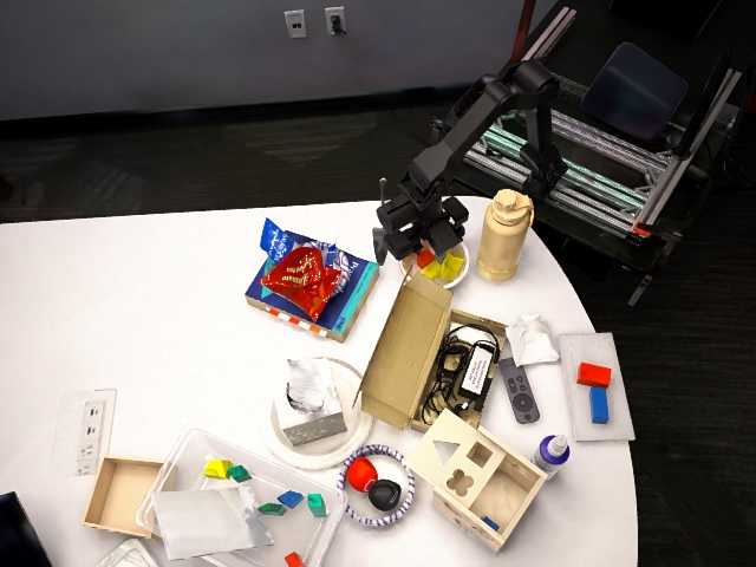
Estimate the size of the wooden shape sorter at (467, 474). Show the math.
True size ≈ 20.8 cm
Endpoints: (420, 439), (521, 515)
Apparent size = √((521 - 420)² + (515 - 439)²) = 126 px
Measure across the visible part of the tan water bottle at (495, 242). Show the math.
True size ≈ 9.0 cm
Endpoints: (480, 239), (522, 250)
Apparent size = √((522 - 480)² + (250 - 239)²) = 43 px
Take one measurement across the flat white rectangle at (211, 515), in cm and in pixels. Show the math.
True size ≈ 11.6 cm
Endpoints: (207, 489), (218, 553)
Apparent size = √((218 - 207)² + (553 - 489)²) = 65 px
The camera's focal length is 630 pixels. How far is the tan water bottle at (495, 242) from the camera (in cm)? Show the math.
Depth = focal length · true size / apparent size = 630 · 9.0 / 43 = 131.9 cm
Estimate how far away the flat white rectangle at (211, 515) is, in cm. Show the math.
Depth = focal length · true size / apparent size = 630 · 11.6 / 65 = 112.4 cm
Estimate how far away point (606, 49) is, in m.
1.750
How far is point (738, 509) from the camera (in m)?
1.890
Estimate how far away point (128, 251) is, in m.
1.509
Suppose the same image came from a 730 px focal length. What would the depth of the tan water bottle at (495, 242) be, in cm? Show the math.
Depth = focal length · true size / apparent size = 730 · 9.0 / 43 = 152.8 cm
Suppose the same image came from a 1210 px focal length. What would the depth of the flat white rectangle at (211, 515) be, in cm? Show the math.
Depth = focal length · true size / apparent size = 1210 · 11.6 / 65 = 215.9 cm
